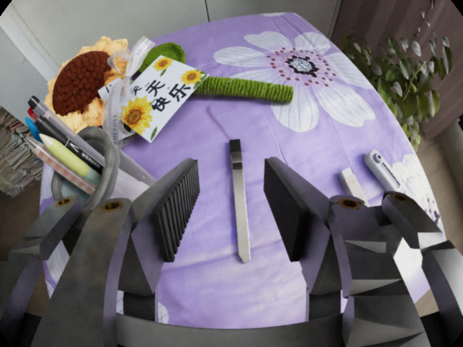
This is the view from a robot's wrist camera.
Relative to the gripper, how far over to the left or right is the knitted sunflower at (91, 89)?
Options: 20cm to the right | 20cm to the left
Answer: 20cm to the left
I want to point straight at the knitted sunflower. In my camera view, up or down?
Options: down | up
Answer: up
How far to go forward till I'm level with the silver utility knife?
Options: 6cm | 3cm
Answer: 6cm
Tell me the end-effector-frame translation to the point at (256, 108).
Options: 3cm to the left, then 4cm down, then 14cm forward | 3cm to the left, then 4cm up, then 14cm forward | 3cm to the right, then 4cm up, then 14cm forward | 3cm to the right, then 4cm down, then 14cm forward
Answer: 3cm to the right, then 4cm up, then 14cm forward
